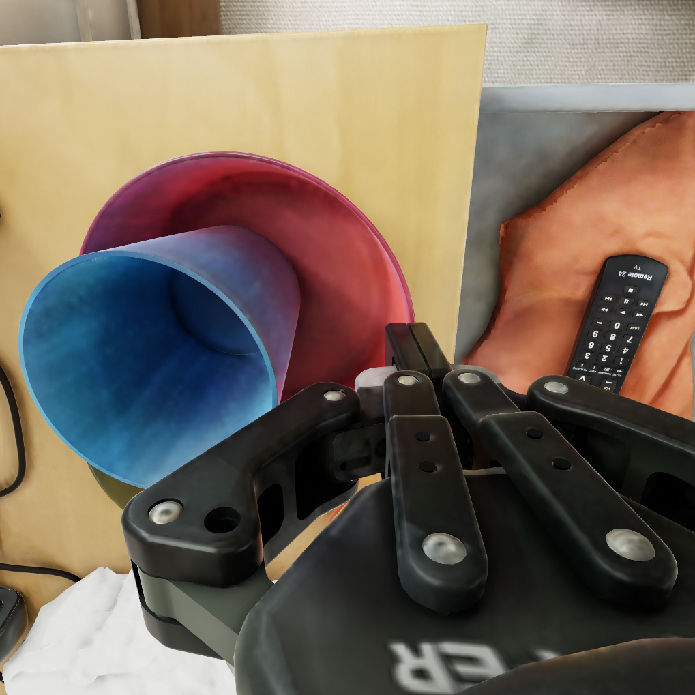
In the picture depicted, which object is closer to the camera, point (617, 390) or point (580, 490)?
point (580, 490)

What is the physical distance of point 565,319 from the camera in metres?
0.48

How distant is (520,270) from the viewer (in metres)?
0.47

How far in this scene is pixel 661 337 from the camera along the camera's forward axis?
47.0 cm

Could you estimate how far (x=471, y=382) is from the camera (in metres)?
0.12

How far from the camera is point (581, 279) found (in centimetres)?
46.1

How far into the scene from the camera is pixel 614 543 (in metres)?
0.07

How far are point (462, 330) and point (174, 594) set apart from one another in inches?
17.93

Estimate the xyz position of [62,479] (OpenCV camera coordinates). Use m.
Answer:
(-0.193, 0.089, 0.340)

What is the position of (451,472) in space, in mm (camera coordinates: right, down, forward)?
(17, 21, 87)

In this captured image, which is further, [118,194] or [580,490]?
[118,194]

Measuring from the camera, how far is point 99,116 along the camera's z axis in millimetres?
240

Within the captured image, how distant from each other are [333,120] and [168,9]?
2.771ft

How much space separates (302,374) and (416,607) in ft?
0.53

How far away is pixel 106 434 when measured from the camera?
0.549ft

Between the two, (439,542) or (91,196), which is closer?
(439,542)

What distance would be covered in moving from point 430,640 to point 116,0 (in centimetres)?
102.9
